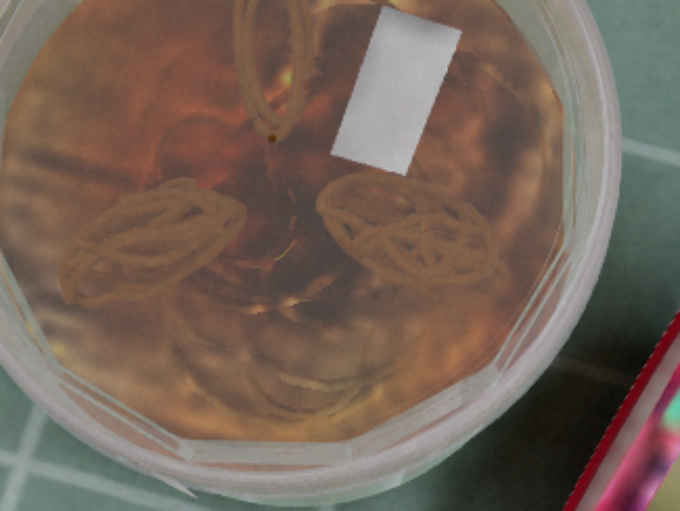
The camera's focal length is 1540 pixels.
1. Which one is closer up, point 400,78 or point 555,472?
Point 400,78
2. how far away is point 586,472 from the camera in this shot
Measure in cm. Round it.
24 centimetres
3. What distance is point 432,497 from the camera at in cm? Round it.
24 centimetres
